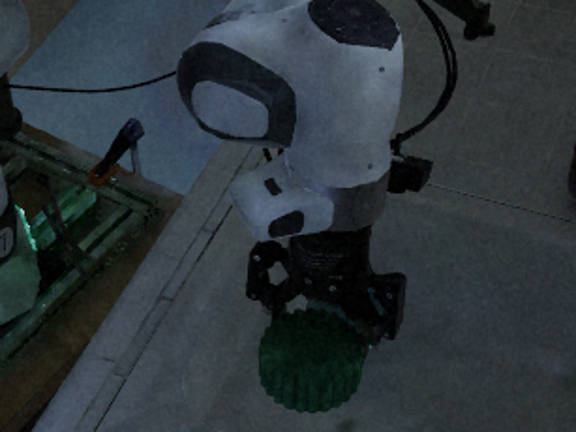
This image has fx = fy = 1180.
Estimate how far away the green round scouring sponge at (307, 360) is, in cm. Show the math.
Real span ≈ 9.5 cm
Edges: (258, 360), (363, 360)
Apparent span = 363 - 258 = 105 px
Distance from the camera = focal length * real span / apparent span = 1180 * 9.5 / 105 = 106.8 cm
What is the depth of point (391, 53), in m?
0.875
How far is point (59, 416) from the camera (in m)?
1.169
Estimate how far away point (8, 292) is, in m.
1.378
